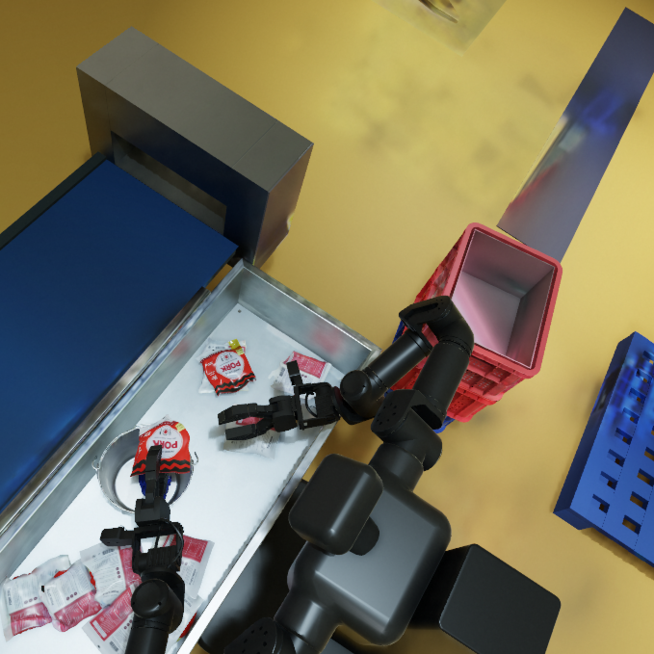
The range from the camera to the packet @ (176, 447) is 1.42 meters.
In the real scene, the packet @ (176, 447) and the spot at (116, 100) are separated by 0.90 meters, point to point.
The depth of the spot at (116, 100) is 1.58 meters.
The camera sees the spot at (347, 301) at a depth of 2.74 meters.
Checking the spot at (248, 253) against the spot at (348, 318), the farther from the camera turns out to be the spot at (348, 318).
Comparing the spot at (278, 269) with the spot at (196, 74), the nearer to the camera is the spot at (196, 74).
